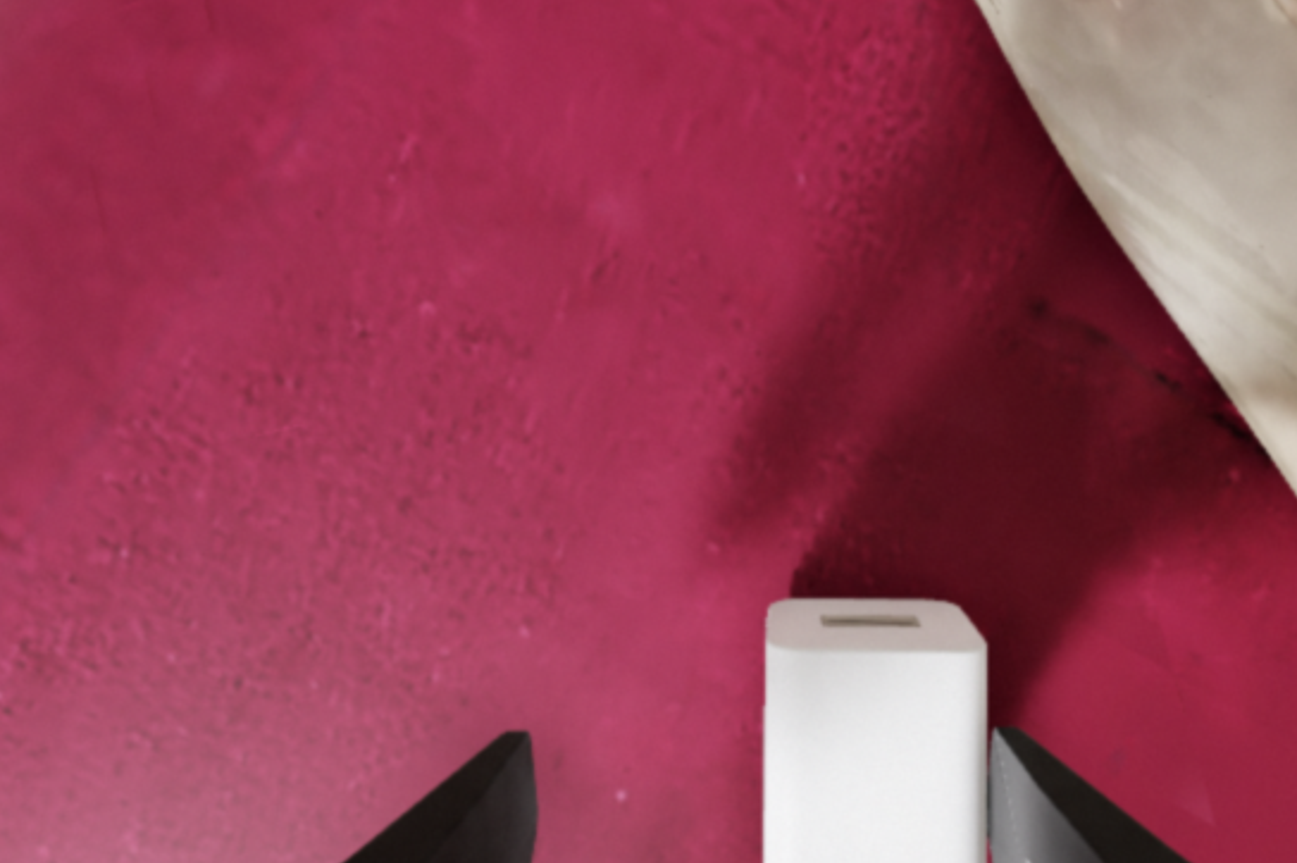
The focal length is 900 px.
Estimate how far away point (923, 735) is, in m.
0.105
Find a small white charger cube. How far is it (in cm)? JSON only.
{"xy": [900, 806], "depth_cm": 10.5}
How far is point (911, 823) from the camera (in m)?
0.105
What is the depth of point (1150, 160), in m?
0.108
